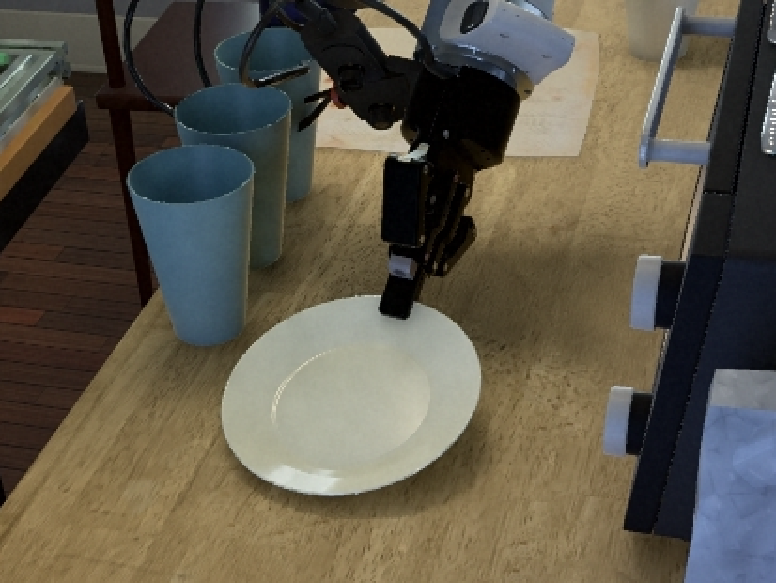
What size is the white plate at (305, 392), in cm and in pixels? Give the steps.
True size ~ 17.0 cm
Edge pixels: (223, 394), (478, 394)
Size in the image = 478 - 223 = 255 px
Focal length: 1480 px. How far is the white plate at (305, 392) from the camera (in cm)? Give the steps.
Distance = focal length * true size / size in the image = 1480 * 17.0 / 255 = 98.7 cm
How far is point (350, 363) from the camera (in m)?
0.993
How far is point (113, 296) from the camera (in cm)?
285.8
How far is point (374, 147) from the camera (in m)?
1.300
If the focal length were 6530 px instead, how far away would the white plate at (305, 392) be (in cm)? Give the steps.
Distance = focal length * true size / size in the image = 6530 * 17.0 / 255 = 435.3 cm
